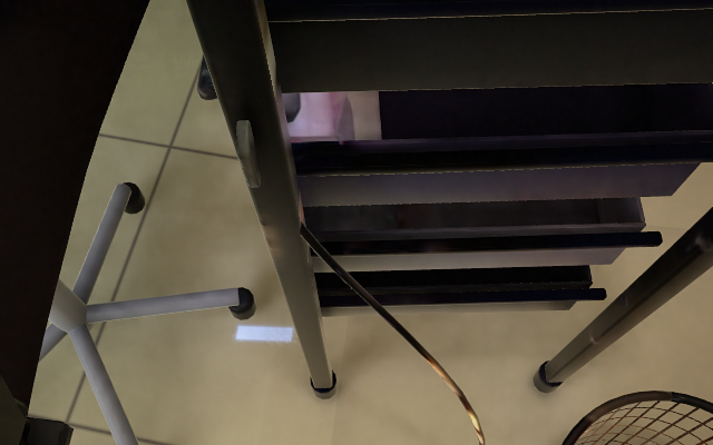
[request] Report the point-to-point distance between the mesh waste basket at (575,431) and pixel (117,224). A rough figure will do. Say it as you would aloud.
[reply] seventy-six centimetres
[request] How far are pixel (414,78) and pixel (691,3) from each other? A rough figure will do. Say it as you would aloud.
[reply] fifteen centimetres
[request] how far is it pixel (298,48) to pixel (472,36)
A rough figure will do. Say it as you would aloud.
[reply] ten centimetres
[request] Need to know the nearer one: the mesh waste basket at (575,431) or pixel (568,117).
[reply] pixel (568,117)
[request] Please determine how far apart pixel (568,117) and pixel (400,296) are. A rough figure will do. Say it as you would aloud.
[reply] twenty-seven centimetres
[request] Could you estimate how far pixel (691,3) is from the camera? A rough figure will do. Say it as you would aloud.
[reply] thirty-four centimetres
[request] Pick the farther one: pixel (414,78) or pixel (117,224).
[reply] pixel (117,224)
